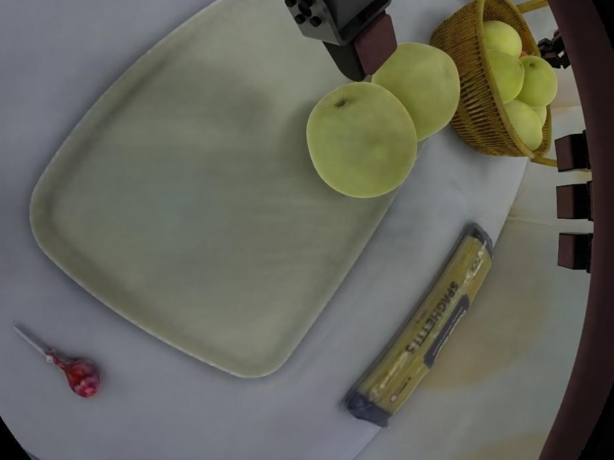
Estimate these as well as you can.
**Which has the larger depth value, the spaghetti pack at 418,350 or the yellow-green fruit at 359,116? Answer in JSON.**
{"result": "spaghetti pack"}

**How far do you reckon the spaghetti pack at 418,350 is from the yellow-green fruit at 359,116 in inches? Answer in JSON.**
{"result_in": 9.4}

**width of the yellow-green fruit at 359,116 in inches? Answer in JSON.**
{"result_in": 2.7}

